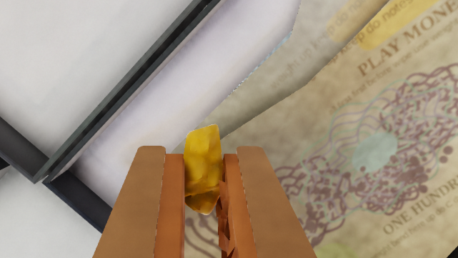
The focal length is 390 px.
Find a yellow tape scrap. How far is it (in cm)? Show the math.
Pixel: (198, 142)
Opposite edges: (202, 128), (204, 215)
Size in the image = sqrt((204 - 202)^2 + (215 - 128)^2) = 87 px
True size: about 1.4 cm
Distance = focal length * true size / size in the image = 390 * 1.4 / 87 = 6.3 cm
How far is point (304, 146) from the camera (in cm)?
11.2
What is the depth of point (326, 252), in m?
0.118
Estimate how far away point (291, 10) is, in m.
0.109
